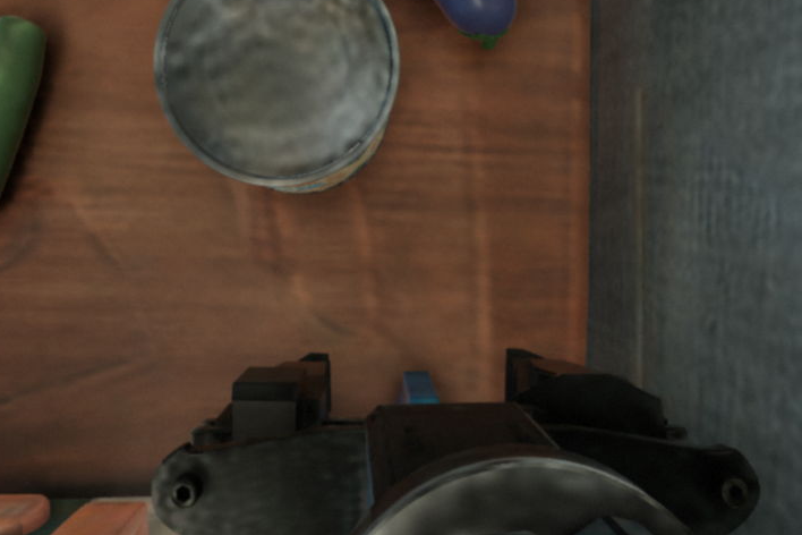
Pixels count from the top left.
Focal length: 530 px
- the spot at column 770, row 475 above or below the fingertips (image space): Below.
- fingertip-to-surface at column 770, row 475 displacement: Right 11.6 centimeters, down 3.1 centimeters and forward 2.1 centimeters.
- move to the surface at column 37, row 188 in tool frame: Left 13.6 centimeters, up 6.5 centimeters and forward 3.5 centimeters.
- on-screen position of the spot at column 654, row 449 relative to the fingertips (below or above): Below.
